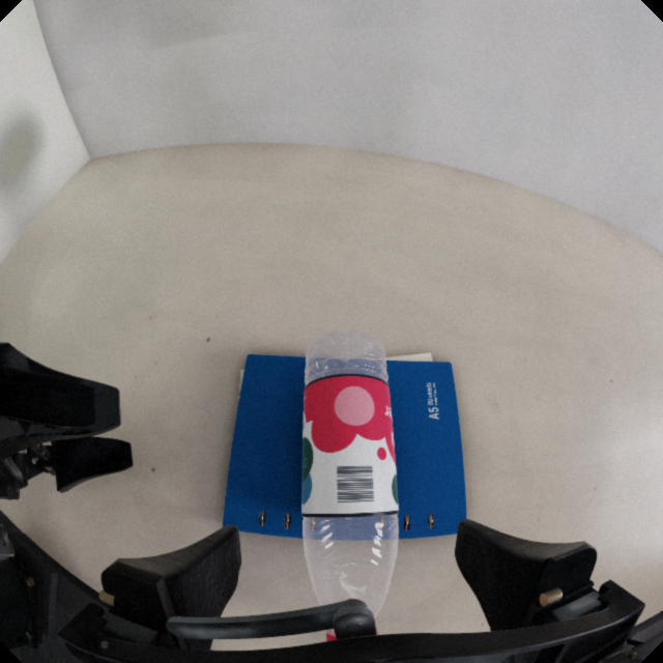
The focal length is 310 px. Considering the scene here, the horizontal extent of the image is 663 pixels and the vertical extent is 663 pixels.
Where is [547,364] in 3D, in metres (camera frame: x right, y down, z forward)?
(0.239, 0.036, 0.288)

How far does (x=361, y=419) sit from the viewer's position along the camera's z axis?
0.602 feet

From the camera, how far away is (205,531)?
0.682ft

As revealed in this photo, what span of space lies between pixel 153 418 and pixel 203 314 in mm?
119

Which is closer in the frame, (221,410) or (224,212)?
(221,410)

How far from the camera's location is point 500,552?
79mm

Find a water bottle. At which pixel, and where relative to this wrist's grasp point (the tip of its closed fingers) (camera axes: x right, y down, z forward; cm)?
(353, 491), offset (0.4, -1.0, 4.0)

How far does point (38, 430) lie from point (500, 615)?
0.202m

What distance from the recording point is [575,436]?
246 millimetres

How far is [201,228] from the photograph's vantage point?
379mm

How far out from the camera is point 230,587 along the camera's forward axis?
94mm

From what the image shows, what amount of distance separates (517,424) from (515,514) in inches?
3.45

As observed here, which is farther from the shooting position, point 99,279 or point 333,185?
point 333,185

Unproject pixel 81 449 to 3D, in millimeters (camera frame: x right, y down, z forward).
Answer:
(-197, 93, 178)

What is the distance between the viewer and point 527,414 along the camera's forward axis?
0.261 metres

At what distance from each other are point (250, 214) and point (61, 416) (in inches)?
13.63

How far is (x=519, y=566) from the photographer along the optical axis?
6.7 cm

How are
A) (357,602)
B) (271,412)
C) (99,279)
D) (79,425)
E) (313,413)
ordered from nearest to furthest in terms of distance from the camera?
(357,602)
(79,425)
(313,413)
(271,412)
(99,279)
